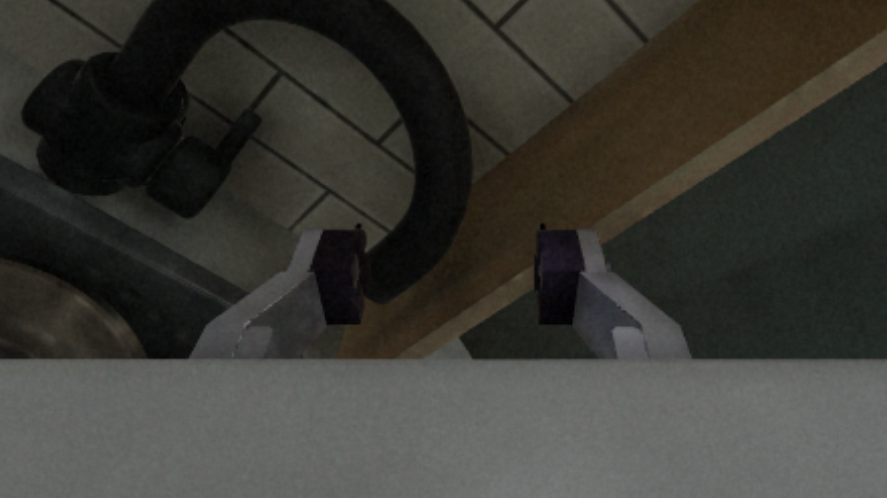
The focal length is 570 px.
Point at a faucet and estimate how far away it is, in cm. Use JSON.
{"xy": [442, 119], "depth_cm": 17.8}
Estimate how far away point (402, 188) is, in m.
0.272
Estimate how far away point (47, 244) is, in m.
0.214
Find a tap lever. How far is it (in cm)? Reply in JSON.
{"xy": [202, 172], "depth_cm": 22.1}
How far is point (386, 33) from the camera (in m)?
0.170
